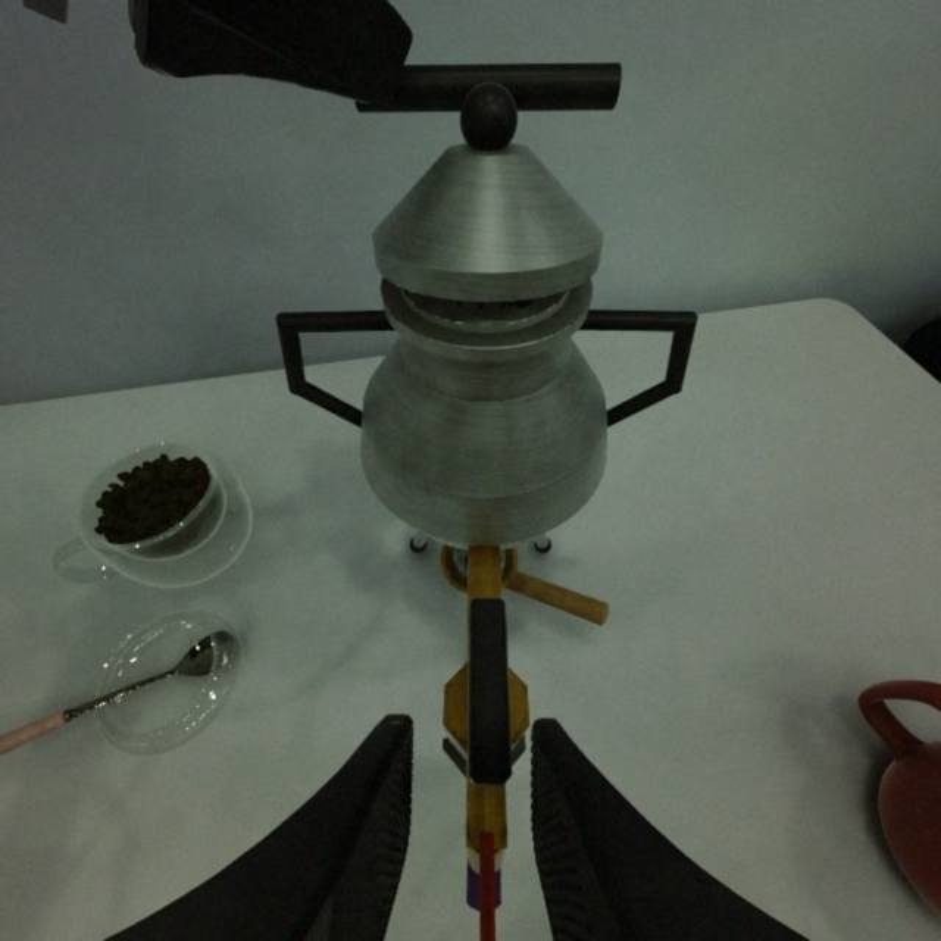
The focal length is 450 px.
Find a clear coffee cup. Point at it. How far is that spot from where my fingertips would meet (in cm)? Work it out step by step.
Where the fingertips would meet: pixel (471, 755), depth ≈ 9.9 cm
Clear coffee cup: pixel (224, 522), depth ≈ 31.3 cm
Forward = object depth − fingertip depth = 31.3 − 9.9 = 21.4 cm
Right of the fingertips ≈ -17.0 cm
Down from the fingertips ≈ -2.6 cm
Distance = √(forward² + right² + down²) = √(21.4² + (-17.0)² + (-2.6)²) = 27.5 cm
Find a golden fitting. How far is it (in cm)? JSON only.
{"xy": [477, 706], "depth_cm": 10.6}
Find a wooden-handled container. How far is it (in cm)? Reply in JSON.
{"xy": [510, 575], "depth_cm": 30.7}
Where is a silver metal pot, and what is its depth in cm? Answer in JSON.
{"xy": [438, 421], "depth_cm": 15.3}
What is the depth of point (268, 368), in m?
0.51
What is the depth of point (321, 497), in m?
0.40
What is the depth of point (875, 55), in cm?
37.6
